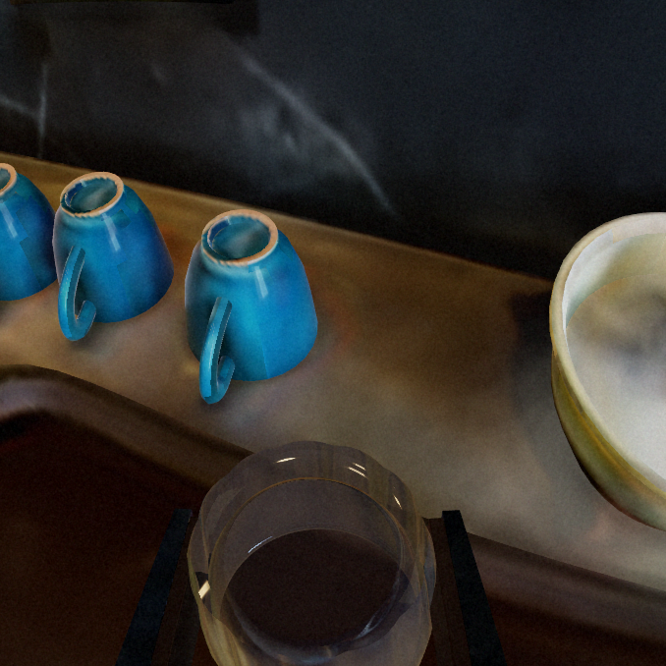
viewer distance to the blue cup located at (233,273) ... 245 millimeters
required jaw opening for the blue cup located at (233,273) ... 57 millimeters
